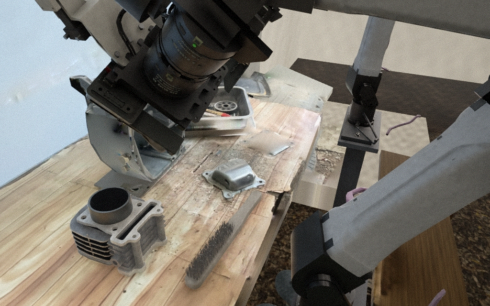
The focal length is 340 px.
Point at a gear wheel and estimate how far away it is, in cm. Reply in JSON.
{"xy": [228, 109], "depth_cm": 95.0}
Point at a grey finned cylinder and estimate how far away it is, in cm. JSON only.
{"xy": [129, 227], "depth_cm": 50.0}
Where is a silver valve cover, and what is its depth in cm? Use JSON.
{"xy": [239, 171], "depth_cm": 68.4}
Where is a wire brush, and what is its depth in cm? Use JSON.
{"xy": [194, 276], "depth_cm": 48.4}
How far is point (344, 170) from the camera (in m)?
0.99
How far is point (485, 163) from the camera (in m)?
0.28
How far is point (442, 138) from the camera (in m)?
0.31
